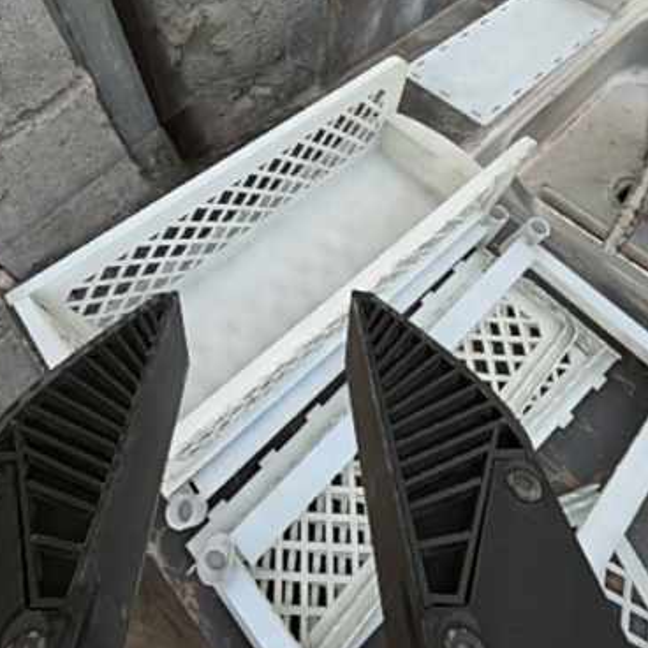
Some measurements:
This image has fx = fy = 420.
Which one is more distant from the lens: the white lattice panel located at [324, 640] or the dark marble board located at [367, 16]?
dark marble board

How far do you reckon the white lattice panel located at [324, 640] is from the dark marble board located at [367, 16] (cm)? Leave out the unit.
62.7

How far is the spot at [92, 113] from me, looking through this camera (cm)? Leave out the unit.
38.3

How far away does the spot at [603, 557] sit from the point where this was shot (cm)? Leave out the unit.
34.6

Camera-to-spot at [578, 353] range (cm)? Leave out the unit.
43.7

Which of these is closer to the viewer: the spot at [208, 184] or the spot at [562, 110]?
spot at [208, 184]

